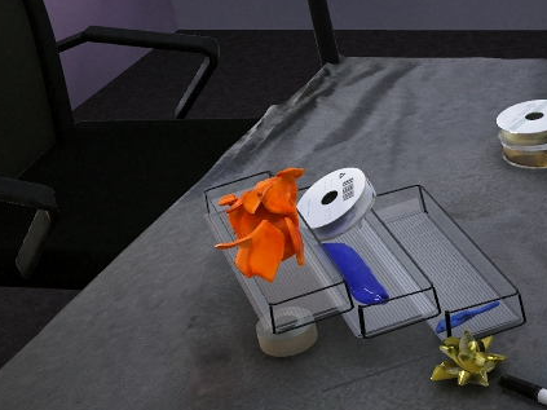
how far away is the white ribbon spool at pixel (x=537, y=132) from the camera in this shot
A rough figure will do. 5ft
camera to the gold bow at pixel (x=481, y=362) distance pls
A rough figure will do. 4ft
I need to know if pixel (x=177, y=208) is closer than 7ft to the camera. Yes
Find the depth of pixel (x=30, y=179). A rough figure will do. 8ft
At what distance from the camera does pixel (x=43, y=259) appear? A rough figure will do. 7ft
